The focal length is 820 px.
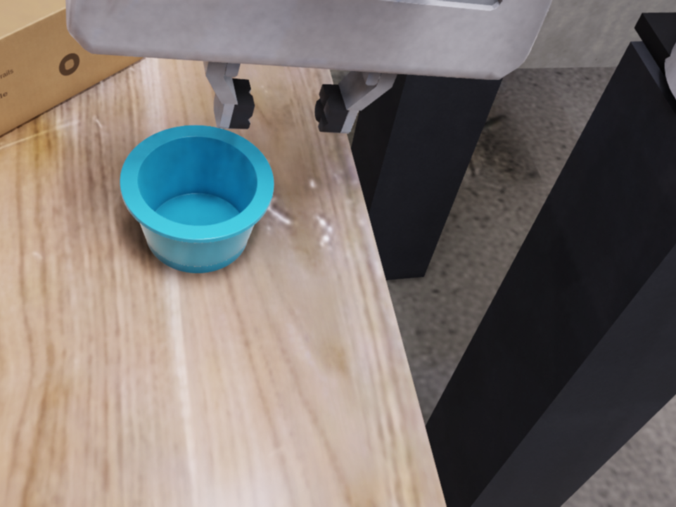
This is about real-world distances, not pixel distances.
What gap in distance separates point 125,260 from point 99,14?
0.152 m

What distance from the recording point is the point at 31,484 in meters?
0.345

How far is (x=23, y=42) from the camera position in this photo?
0.427m

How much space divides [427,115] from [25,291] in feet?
2.715

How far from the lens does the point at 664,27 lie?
1.942ft

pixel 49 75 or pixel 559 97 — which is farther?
pixel 559 97

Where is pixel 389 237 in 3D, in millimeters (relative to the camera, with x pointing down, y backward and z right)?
(-27, -1372, 87)

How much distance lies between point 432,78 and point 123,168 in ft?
2.476

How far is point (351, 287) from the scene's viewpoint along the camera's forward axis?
43.0 cm

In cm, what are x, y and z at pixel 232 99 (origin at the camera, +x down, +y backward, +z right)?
(-6.9, -36.4, -4.7)

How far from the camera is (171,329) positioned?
0.400 meters

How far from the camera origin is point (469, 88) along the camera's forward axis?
3.685ft

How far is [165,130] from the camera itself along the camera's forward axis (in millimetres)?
420

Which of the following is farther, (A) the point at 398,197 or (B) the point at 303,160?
(A) the point at 398,197

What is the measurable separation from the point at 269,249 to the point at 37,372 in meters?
0.132

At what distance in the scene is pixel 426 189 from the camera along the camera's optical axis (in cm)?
128.5

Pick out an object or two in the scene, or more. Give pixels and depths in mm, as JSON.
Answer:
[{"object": "blue round container", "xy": [200, 198], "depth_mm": 449}]

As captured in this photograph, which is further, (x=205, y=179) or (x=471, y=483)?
(x=471, y=483)
